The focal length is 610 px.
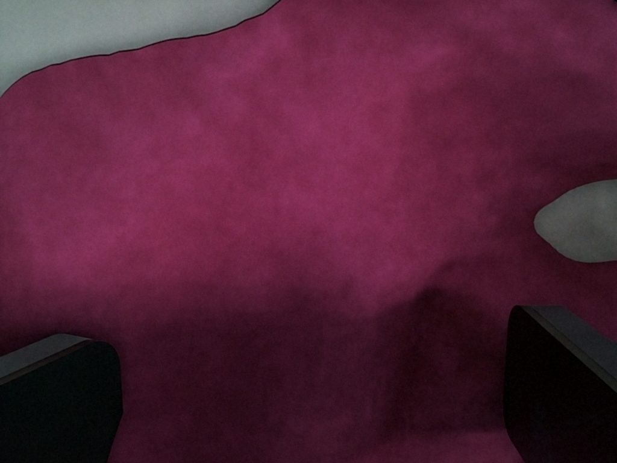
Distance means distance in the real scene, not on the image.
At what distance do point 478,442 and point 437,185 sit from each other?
42 mm

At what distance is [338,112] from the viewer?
87 millimetres

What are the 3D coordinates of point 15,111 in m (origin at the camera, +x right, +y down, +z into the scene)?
(-0.042, -0.017, 0.089)

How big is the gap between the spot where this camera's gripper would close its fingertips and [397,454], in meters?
0.020

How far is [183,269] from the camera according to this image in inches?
3.42

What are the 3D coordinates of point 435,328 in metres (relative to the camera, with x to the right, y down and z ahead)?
(0.021, 0.016, 0.102)

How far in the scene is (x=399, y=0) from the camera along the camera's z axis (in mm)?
90

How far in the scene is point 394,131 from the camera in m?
0.091

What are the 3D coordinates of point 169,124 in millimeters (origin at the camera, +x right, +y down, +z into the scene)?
(-19, -15, 86)

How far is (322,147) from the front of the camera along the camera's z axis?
0.087 metres

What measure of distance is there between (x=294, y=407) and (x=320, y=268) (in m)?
0.020

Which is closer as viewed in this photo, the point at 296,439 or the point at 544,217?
the point at 296,439

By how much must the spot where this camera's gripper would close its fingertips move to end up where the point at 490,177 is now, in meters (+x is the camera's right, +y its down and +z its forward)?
(0.029, -0.030, 0.004)

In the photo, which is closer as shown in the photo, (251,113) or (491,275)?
(251,113)

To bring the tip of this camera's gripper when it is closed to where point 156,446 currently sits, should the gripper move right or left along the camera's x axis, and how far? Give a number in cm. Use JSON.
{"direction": "left", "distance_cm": 2.1}

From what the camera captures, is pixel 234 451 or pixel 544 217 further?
pixel 544 217

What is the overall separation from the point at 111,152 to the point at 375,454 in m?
0.060

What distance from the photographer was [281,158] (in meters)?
0.087

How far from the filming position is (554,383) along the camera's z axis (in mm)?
80

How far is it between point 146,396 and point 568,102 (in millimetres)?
72

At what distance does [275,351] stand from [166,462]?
2.1 centimetres

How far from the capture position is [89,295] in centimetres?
8.2

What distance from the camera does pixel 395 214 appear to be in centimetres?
9.2
